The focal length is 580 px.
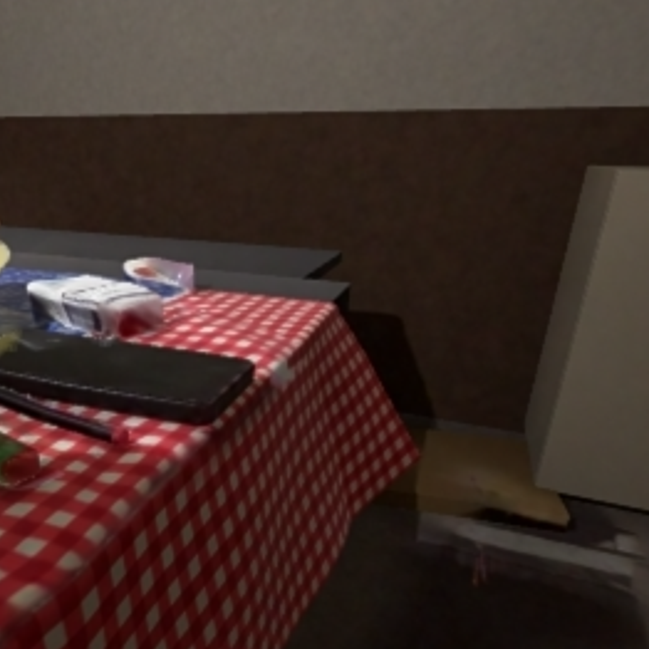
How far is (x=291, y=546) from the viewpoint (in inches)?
14.49

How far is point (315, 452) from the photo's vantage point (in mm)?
435

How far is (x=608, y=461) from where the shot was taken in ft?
5.356

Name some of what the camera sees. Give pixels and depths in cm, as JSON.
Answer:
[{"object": "black phone", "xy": [209, 377], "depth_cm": 30.7}]

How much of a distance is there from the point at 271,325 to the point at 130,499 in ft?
0.886

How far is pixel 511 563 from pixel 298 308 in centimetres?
114.9

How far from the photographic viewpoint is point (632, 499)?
5.386 ft

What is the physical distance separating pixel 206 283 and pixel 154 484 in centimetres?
40.3

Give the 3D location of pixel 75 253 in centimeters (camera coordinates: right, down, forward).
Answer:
(-65.7, -16.9, 142.3)

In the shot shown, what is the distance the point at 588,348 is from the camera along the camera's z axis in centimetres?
158.0

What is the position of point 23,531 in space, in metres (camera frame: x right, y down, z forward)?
(-0.109, 0.075, 0.182)

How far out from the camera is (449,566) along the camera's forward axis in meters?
1.371

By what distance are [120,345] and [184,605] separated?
0.170 metres

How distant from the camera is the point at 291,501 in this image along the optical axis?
37.8 centimetres

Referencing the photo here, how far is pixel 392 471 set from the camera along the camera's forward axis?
0.541 meters
